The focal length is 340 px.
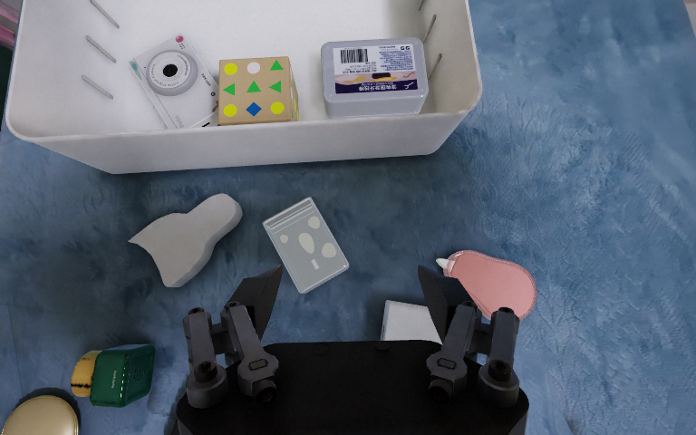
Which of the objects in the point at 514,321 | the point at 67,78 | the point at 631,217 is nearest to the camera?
the point at 514,321

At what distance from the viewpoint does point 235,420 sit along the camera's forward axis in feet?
0.28

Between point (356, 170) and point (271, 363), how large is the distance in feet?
0.78

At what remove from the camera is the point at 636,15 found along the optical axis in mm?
352

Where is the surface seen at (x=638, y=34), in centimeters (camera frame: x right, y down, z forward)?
(29.3, -18.4, 34.7)

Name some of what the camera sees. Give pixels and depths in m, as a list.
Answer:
- green bottle [130,365]: 0.247 m
- translucent container [309,253]: 0.270 m

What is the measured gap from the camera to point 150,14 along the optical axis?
0.35 m

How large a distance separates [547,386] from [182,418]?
0.954 feet

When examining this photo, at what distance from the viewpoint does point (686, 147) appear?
32.1 cm

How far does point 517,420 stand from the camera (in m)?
0.08

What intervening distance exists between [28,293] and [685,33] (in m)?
0.66

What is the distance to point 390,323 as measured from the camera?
25.9 centimetres

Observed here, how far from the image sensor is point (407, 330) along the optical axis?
258 mm

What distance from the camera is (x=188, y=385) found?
87 millimetres

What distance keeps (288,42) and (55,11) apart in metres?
0.19

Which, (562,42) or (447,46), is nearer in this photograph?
(447,46)

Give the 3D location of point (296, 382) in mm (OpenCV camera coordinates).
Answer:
(-14, 47, 97)

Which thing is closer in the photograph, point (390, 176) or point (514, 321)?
point (514, 321)
